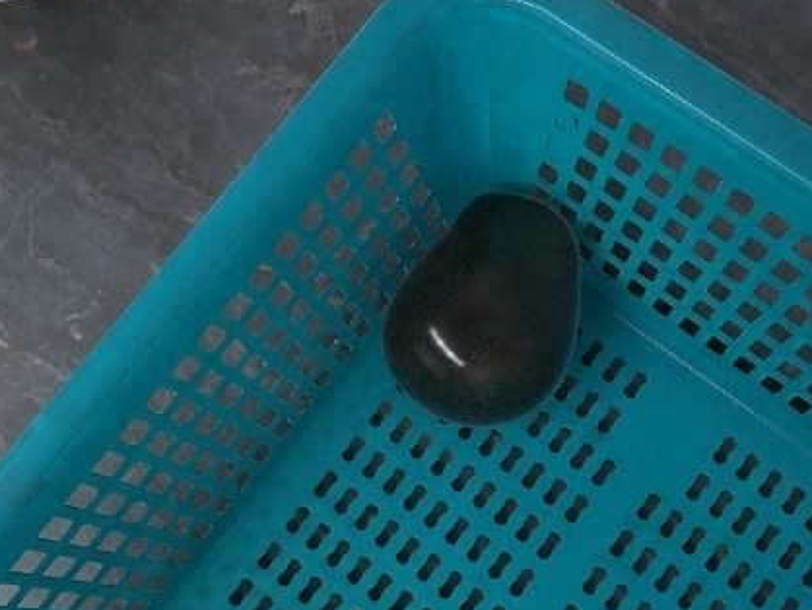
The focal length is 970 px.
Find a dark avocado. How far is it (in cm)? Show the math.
Pixel: (461, 335)
Opposite edges: (422, 409), (565, 219)
Span in the image = sqrt((565 - 422)**2 + (409 - 219)**2) = 238 px
Actual span ~ 7.3 cm
Depth = focal length * actual span / span in the image = 970 * 7.3 / 238 = 29.8 cm
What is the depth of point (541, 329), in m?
0.285
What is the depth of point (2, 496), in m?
0.233
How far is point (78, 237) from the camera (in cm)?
36.1
